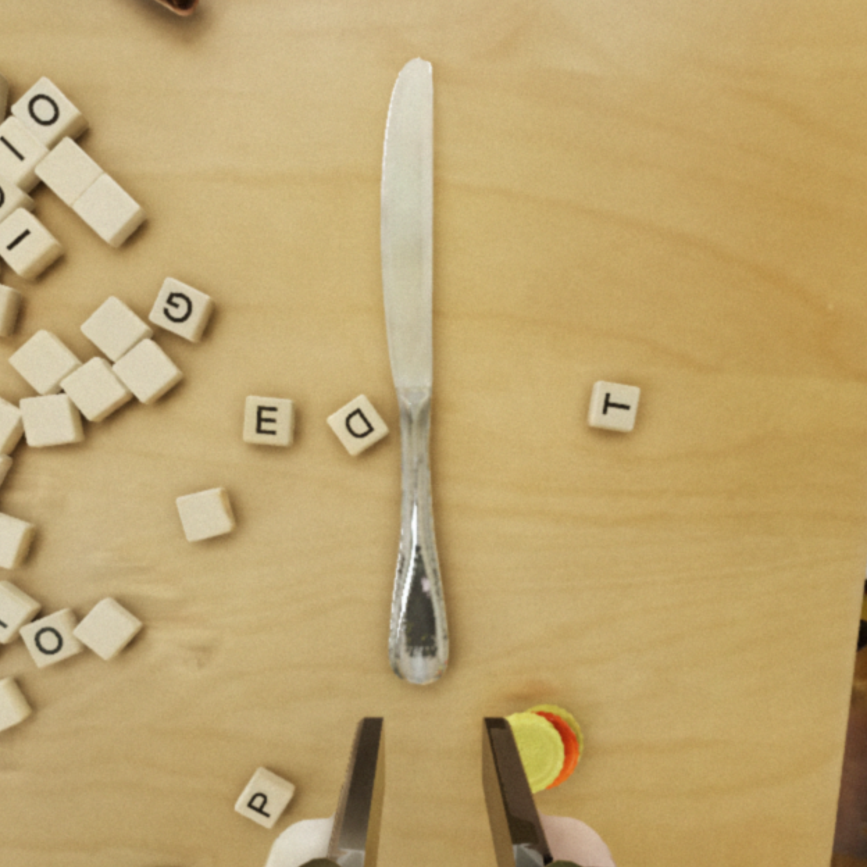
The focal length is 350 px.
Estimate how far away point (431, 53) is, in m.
0.141
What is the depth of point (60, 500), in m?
0.144
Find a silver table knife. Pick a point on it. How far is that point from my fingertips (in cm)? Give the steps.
Where the fingertips would meet: pixel (434, 747), depth ≈ 10.2 cm
Silver table knife: pixel (402, 160), depth ≈ 14.0 cm
Ahead = object depth - fingertip depth = 14.0 - 10.2 = 3.8 cm
Right of the fingertips ≈ -1.2 cm
Down from the fingertips ≈ -20.9 cm
Straight-line distance = √(ahead² + right² + down²) = √(3.8² + (-1.2)² + (-20.9)²) = 21.3 cm
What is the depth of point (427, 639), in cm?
14.5
